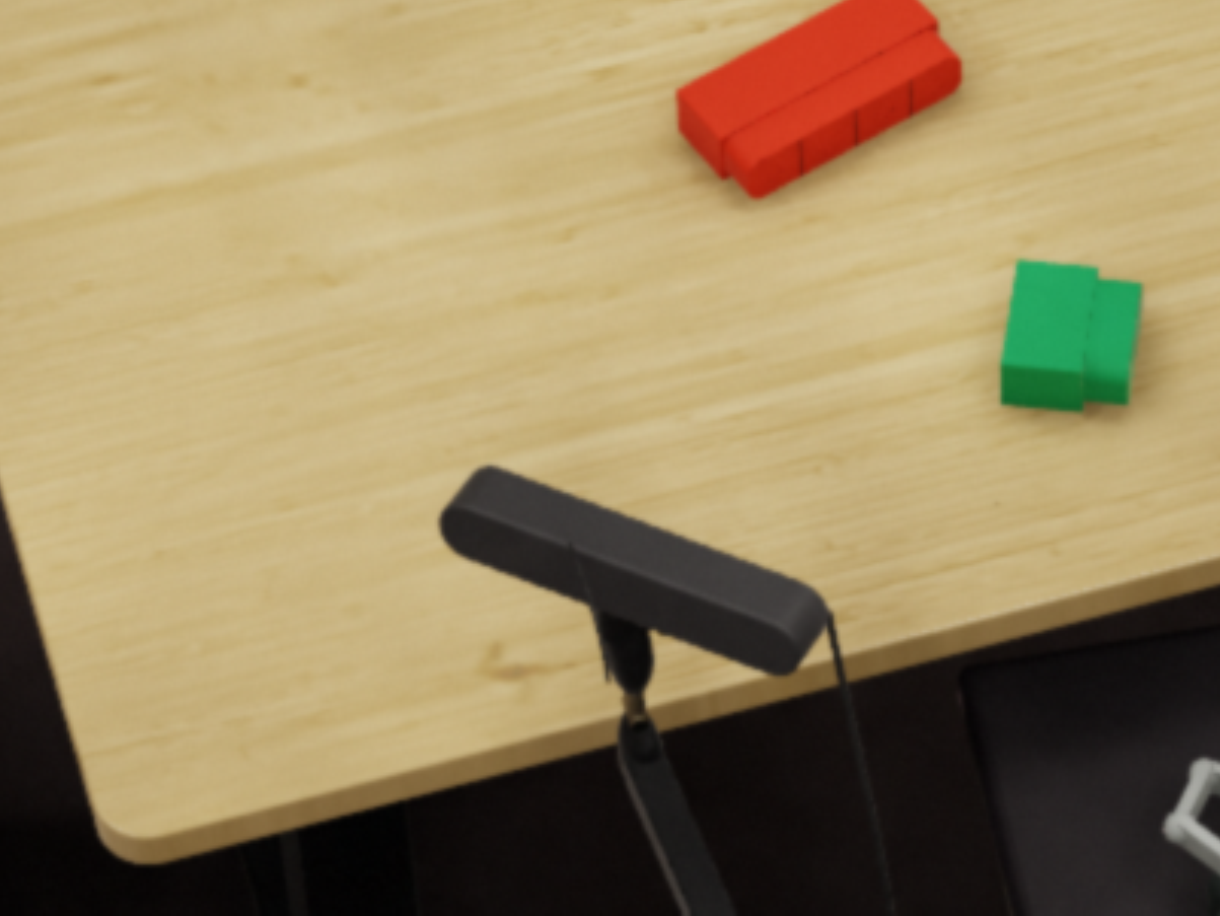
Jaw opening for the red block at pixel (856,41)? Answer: 0.06 meters wide.
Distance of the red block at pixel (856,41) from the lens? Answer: 3.65 meters from the camera.
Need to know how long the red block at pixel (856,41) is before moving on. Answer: Looks like 0.13 meters.
